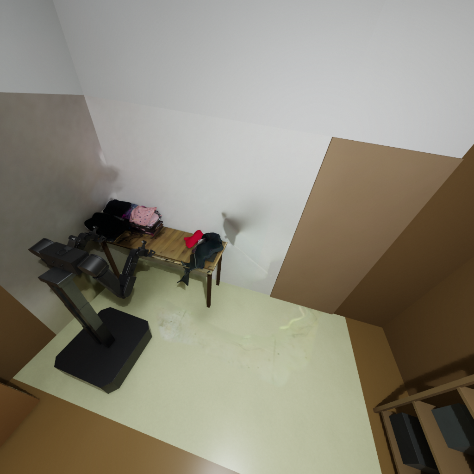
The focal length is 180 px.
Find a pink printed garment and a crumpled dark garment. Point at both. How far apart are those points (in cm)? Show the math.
Pink printed garment: pixel (140, 213), depth ≈ 212.1 cm
Crumpled dark garment: pixel (204, 250), depth ≈ 194.4 cm
Offset in the image plane ≈ 88.8 cm
Depth offset = 212.1 - 194.4 = 17.7 cm
Distance = √(offset in the image plane² + depth offset²) = √(88.8² + 17.7²) = 90.5 cm
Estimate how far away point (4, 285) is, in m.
1.47
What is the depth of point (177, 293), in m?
2.56
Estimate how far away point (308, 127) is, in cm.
141.3
